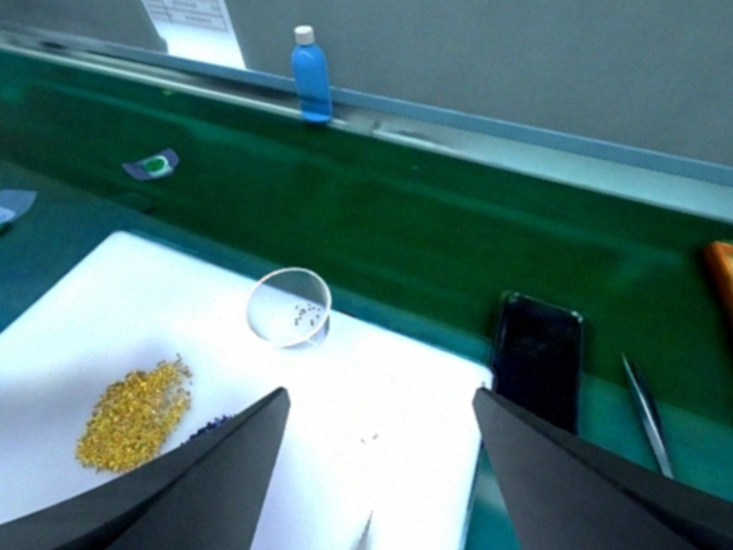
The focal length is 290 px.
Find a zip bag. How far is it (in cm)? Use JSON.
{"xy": [20, 204], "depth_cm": 41.0}
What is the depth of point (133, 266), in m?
0.328
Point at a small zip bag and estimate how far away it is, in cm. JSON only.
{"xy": [142, 172], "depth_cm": 44.9}
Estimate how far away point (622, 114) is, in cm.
40.3
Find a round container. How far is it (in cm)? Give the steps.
Location: (267, 310)
Endpoints: (287, 268), (287, 356)
Apparent span = 356 - 268 = 88 px
Physical span ≈ 7.7 cm
Distance from the camera = focal length * physical span / apparent span = 290 * 7.7 / 88 = 25.4 cm
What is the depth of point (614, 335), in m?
0.300
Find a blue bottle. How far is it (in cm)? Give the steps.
Location: (320, 106)
Endpoints: (294, 76), (327, 72)
Apparent span = sqrt((327 - 294)^2 + (76 - 72)^2) = 33 px
Physical span ≈ 5.2 cm
Distance from the camera = focal length * physical span / apparent span = 290 * 5.2 / 33 = 45.7 cm
